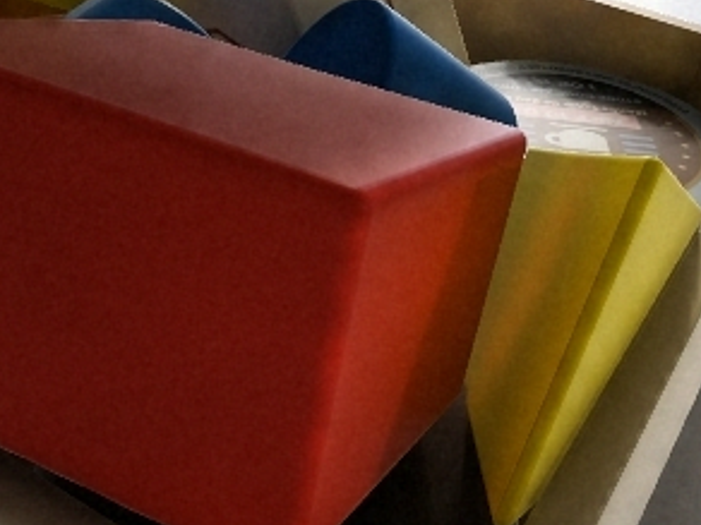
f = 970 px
**Question:** Check: point 231,73 nearer than 20 centimetres to camera?
**Answer:** yes

**Question:** How far back from the lens is the red block @ 171,281?
**Answer:** 5.8 centimetres

**Question:** what depth is point 344,322 at
**Answer:** 5.4 centimetres

**Question:** Need depth of point 198,80 from the camera.
**Answer:** 7.0 centimetres

